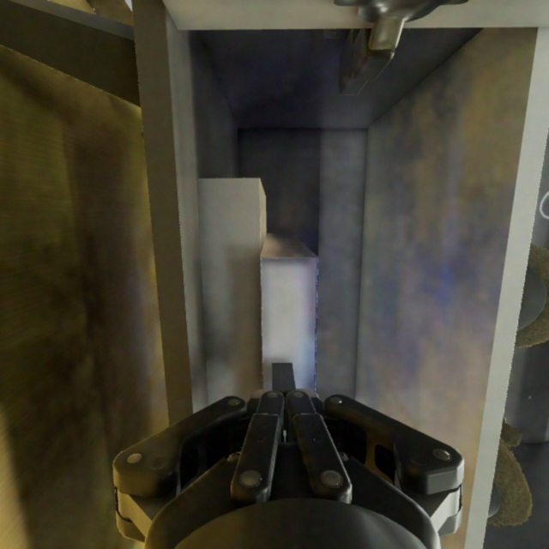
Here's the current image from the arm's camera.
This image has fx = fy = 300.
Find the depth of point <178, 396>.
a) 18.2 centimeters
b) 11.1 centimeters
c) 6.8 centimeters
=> a
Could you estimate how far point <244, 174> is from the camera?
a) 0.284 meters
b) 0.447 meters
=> b
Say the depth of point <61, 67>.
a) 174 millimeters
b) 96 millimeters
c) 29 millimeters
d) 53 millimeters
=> a
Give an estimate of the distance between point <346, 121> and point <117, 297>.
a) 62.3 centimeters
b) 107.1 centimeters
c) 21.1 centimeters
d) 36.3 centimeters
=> d
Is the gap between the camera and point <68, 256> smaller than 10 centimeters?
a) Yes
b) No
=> b
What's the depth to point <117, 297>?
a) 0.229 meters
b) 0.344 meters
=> b
